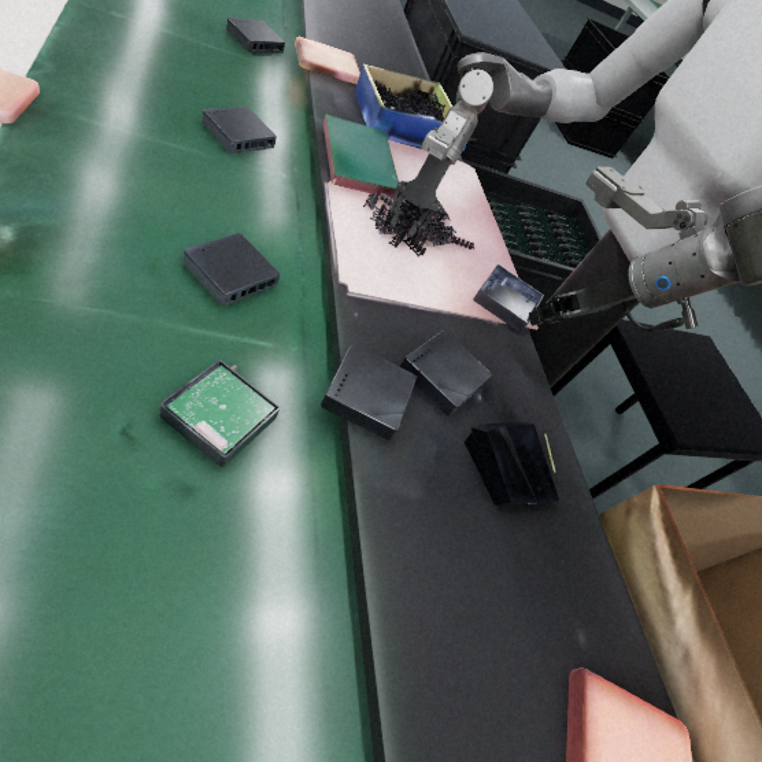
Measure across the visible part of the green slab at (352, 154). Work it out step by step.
Actual size ≈ 15.0 cm
Endpoints: (326, 148), (394, 165)
Size in the image = √((394 - 326)² + (165 - 148)²) = 70 px
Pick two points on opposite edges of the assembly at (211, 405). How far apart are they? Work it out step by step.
Actual size ≈ 11.6 cm
Endpoints: (185, 383), (253, 439)
Size in the image = √((253 - 185)² + (439 - 383)²) = 88 px
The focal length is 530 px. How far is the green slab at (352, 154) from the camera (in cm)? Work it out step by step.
Distance = focal length × actual size / size in the image = 530 × 15.0 / 70 = 113.6 cm
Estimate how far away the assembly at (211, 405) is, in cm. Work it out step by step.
Distance = focal length × actual size / size in the image = 530 × 11.6 / 88 = 69.9 cm
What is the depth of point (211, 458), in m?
0.672
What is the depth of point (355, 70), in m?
1.368
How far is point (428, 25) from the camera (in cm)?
171.0
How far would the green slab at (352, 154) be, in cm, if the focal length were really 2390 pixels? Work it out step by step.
Distance = focal length × actual size / size in the image = 2390 × 15.0 / 70 = 512.1 cm
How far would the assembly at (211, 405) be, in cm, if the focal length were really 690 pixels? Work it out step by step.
Distance = focal length × actual size / size in the image = 690 × 11.6 / 88 = 91.0 cm
